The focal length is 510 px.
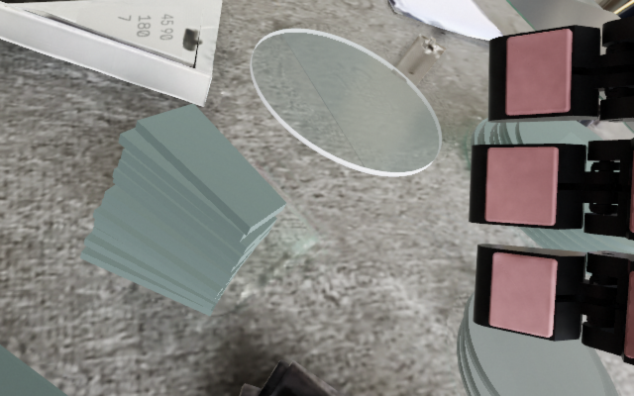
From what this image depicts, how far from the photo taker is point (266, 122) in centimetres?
35.0

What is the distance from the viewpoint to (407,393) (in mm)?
256

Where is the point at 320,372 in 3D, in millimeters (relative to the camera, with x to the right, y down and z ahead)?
(2, 84, 243)

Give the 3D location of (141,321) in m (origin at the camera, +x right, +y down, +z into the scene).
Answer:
(-0.077, 0.054, 0.222)

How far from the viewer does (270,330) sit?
247 mm

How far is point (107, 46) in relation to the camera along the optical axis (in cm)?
30.0

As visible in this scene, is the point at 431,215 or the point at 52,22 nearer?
the point at 52,22

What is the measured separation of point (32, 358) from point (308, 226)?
157mm

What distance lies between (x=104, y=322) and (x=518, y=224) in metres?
0.169

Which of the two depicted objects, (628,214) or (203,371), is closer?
(628,214)

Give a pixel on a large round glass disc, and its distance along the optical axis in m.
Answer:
(336,108), 0.390 m

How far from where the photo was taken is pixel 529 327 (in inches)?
6.08

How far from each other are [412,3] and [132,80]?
0.404 metres

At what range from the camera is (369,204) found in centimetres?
34.0

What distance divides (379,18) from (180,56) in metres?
0.282

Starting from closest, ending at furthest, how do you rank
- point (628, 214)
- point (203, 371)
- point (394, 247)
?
1. point (628, 214)
2. point (203, 371)
3. point (394, 247)

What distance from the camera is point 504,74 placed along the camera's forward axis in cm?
15.8

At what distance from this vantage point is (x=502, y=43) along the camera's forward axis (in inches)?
6.20
